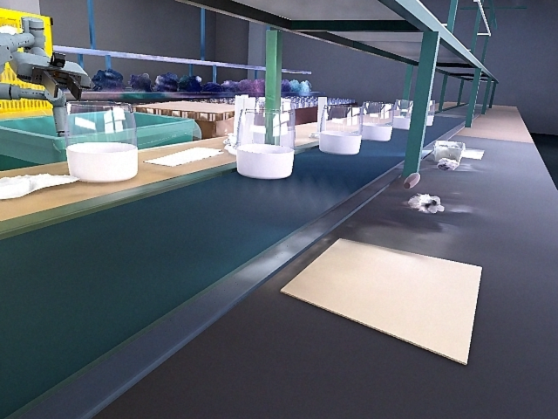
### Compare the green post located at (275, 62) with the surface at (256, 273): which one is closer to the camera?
the surface at (256, 273)

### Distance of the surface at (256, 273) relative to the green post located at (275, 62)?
0.945m

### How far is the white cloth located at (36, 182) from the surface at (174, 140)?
0.732m

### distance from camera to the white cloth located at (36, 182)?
0.859m

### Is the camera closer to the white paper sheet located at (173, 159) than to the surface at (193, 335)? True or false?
false

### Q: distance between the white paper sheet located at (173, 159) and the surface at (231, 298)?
0.846m

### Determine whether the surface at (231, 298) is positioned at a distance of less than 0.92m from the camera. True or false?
true

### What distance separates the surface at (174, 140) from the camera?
1.556m

